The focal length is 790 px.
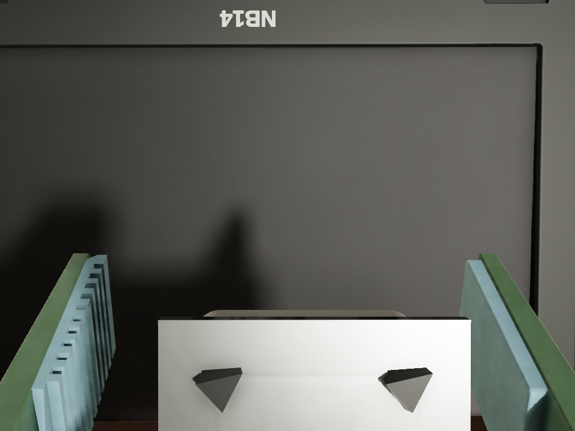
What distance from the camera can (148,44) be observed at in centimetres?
38.6

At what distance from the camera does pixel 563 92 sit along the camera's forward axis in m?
0.395

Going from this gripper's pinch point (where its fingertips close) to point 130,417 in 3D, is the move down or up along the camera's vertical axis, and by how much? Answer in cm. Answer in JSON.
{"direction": "down", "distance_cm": 8.4}

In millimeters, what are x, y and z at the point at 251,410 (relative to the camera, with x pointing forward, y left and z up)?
(69, 3, -17)

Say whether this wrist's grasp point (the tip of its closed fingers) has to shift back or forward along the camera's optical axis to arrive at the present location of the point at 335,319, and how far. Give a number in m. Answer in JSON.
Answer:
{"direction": "back", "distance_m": 0.106}

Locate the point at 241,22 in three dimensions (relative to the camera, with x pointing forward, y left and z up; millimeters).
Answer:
(387, 22, 94)

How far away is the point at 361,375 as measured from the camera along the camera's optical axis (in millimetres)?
69

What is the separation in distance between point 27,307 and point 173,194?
0.093 m

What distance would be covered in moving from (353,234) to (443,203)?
0.048 m

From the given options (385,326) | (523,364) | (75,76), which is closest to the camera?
(385,326)

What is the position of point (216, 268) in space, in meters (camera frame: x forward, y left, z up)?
(0.399, 0.036, -0.027)

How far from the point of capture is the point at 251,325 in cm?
6.9

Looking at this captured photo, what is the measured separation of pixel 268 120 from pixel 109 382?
155mm

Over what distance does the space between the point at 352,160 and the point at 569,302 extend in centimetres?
12.9

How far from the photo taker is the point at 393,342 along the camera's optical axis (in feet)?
0.226

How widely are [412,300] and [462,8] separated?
0.482 ft

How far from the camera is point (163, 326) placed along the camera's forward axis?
0.068 meters

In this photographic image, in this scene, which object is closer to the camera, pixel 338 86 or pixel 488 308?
pixel 488 308

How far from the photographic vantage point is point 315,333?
0.225 feet

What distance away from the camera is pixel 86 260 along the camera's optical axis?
6.56 inches

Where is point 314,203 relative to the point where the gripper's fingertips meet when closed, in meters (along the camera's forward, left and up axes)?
(0.223, -0.014, 0.025)

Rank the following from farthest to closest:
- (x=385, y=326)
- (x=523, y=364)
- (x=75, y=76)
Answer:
(x=75, y=76) > (x=523, y=364) > (x=385, y=326)

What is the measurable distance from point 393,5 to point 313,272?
0.450 ft

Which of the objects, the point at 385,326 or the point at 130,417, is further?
the point at 130,417

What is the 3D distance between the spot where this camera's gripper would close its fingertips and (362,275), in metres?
0.231

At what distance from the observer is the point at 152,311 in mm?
399
